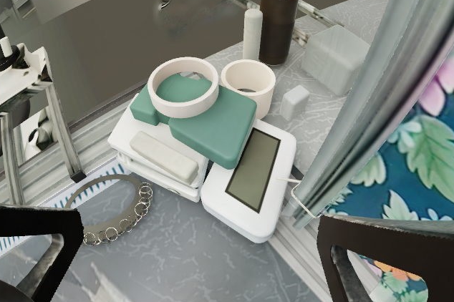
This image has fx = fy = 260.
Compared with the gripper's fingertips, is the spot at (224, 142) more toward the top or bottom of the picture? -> The spot at (224, 142) is closer to the top edge than the gripper's fingertips.
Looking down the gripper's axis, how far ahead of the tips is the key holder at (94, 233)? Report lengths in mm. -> Close to 190 mm.
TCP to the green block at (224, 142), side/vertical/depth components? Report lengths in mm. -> You'd move 5 mm to the right, 5 mm up and 204 mm forward.
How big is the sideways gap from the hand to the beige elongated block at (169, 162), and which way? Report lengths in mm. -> About 54 mm to the left, I think.
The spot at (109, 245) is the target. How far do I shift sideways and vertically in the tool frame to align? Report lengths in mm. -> To center the spot at (109, 245) on the tool axis, the gripper moves 143 mm to the left and 128 mm down.
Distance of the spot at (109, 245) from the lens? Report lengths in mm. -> The camera is 282 mm from the spot at (109, 245).
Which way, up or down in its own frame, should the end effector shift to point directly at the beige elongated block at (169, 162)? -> For pointing at the beige elongated block at (169, 162), the required vertical shift in the tool frame is down.
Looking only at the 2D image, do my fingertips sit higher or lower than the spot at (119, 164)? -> The fingertips are lower in the 2D image.
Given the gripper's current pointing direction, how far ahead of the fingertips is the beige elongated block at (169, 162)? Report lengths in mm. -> 186 mm forward.
